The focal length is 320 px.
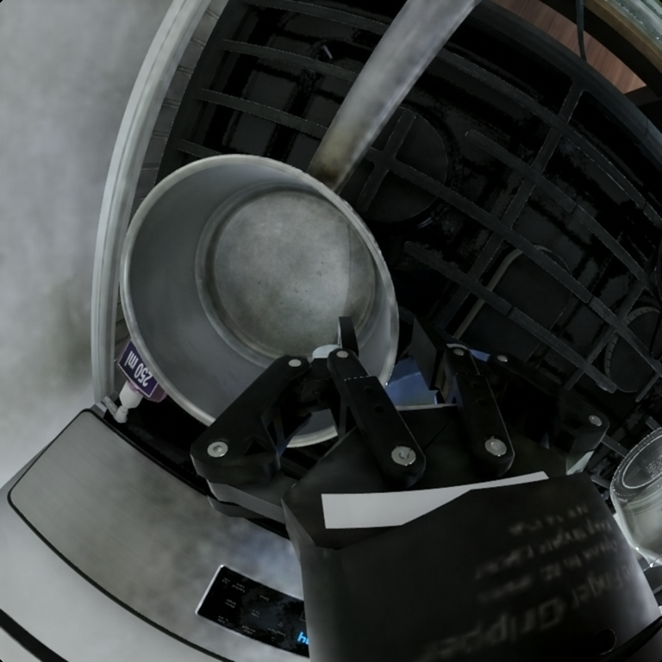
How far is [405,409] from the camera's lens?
0.099 metres

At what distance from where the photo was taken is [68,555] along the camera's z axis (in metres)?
0.190

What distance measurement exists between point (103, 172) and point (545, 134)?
444 mm

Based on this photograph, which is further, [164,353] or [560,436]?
[164,353]

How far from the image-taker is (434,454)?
80mm

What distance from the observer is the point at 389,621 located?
3.1 cm

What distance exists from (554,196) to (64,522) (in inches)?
21.50

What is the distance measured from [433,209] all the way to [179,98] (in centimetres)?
35.4

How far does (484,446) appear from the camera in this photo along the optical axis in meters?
0.072

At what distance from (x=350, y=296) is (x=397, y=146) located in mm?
124

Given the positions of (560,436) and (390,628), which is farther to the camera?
(560,436)

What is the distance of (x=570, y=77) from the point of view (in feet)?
0.466

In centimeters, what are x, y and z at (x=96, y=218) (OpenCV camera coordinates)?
(-27.6, -13.2, 29.1)

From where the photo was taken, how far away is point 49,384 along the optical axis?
323mm

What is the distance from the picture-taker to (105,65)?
0.568 feet

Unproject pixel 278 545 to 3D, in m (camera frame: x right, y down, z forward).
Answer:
(-0.059, 0.241, 0.302)

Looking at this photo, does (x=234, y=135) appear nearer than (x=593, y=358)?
No

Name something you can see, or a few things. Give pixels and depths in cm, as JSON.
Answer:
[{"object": "black stovetop", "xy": [574, 64], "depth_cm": 13.4}]
